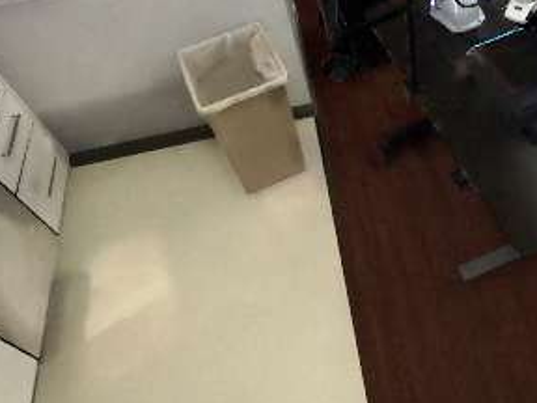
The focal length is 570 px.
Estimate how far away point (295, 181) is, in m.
2.811
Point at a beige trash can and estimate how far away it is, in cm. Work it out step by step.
Position in the image: (250, 138)
Edge pixels: (225, 156), (296, 126)
Apparent size = √((296 - 225)² + (156 - 126)²) = 77 px
Actual size ≈ 33.9 cm
Distance from the camera = focal length · actual size / apparent size = 570 · 33.9 / 77 = 250.9 cm
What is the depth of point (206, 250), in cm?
263.8
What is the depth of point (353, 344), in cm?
229.6
